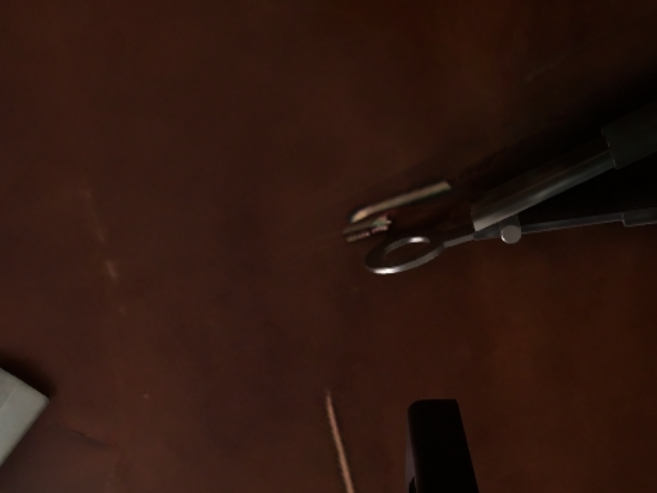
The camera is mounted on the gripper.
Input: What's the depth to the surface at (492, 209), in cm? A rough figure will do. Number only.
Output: 29
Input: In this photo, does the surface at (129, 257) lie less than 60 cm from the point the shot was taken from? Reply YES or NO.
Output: YES
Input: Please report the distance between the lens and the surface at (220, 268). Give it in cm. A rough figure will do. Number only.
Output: 32
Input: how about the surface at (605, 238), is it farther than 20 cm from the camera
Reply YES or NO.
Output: YES
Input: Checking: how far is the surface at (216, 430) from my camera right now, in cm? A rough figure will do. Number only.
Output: 34
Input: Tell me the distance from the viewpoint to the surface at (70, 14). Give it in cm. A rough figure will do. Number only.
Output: 30
